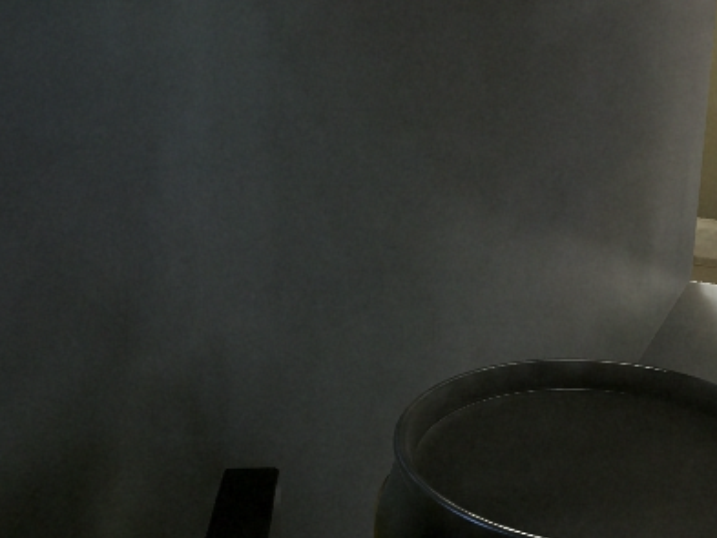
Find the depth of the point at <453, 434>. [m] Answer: 0.164 m
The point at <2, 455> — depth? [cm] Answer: 15.5 cm
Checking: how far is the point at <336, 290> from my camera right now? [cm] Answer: 24.0 cm
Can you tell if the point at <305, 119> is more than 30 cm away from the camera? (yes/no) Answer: no
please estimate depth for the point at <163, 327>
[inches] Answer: 7.3 in
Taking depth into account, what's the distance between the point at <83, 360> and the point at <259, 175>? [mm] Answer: 52 mm
